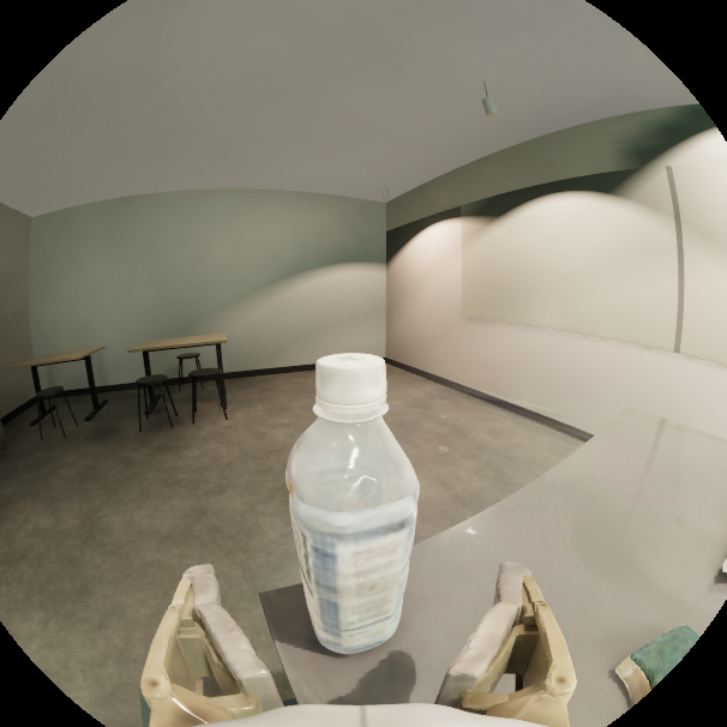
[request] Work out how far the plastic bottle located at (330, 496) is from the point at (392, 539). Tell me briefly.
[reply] distance from the plastic bottle located at (330, 496) to the point at (392, 539) is roughly 3.9cm
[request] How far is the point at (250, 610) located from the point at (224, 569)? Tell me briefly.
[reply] The direct distance between the point at (250, 610) and the point at (224, 569) works out to 25.8cm.
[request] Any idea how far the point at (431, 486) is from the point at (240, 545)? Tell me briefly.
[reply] Measured in 3D, the distance from the point at (431, 486) to the point at (240, 545) is 114.5cm.
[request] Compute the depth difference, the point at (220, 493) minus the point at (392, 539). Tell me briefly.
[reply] Relative to the camera, the point at (220, 493) is deeper than the point at (392, 539) by 142.5cm.
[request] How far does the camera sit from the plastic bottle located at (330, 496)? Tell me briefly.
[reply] From the lens, the plastic bottle located at (330, 496) is about 10.7cm away.
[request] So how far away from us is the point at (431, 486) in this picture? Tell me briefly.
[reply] The range from the camera to the point at (431, 486) is 170.4cm.
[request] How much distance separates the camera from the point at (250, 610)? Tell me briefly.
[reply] The point at (250, 610) lies at roughly 81.0cm from the camera.
